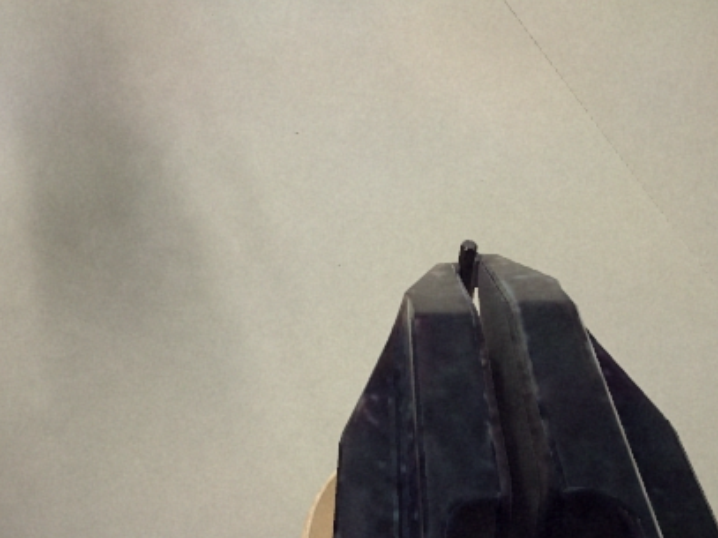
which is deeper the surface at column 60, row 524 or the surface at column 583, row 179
The surface at column 583, row 179.
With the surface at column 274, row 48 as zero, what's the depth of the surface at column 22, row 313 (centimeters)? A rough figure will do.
About -12 cm.
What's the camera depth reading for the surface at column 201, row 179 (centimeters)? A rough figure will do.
About 40 cm.
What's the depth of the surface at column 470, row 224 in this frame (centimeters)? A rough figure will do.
About 38 cm.
